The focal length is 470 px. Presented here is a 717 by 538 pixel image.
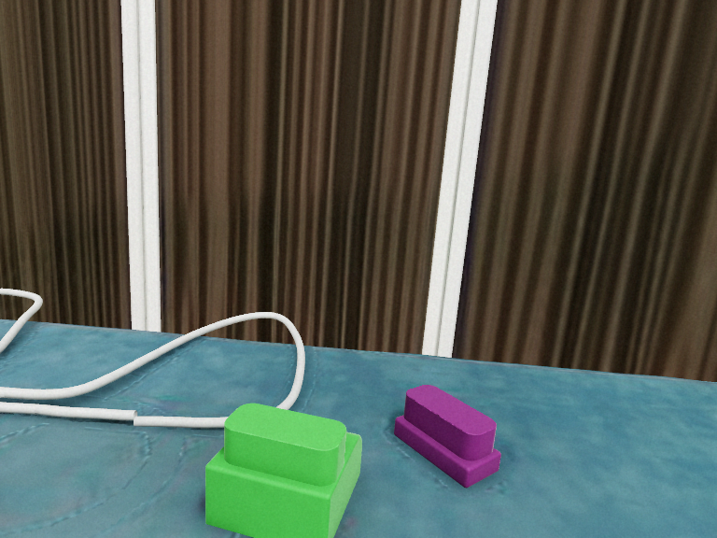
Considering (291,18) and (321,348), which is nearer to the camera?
(321,348)

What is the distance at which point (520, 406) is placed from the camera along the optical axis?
0.363 m

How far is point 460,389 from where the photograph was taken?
0.384m

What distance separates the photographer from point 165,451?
0.915ft

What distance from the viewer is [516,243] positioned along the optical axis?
71.2cm

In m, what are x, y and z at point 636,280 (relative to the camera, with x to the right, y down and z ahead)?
(0.377, 0.016, 0.644)

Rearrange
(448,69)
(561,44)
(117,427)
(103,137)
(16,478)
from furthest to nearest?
(103,137) > (448,69) > (561,44) > (117,427) > (16,478)

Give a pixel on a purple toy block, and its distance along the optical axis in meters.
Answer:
(432, 408), 0.290 meters

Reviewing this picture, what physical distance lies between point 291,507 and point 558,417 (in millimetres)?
226

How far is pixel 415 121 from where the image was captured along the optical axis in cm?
73.3

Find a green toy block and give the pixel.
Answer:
(301, 484)

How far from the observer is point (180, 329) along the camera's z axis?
90.9 cm

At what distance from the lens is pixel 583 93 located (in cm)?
63.5

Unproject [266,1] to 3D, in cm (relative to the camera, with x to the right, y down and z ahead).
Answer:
(-14.4, -42.0, 74.4)

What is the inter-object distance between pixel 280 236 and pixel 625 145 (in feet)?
1.763

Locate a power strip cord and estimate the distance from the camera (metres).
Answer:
(122, 416), 0.299 metres

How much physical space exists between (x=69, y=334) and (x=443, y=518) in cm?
36.6

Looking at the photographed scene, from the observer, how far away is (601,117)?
0.631 metres

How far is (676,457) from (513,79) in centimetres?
53.6
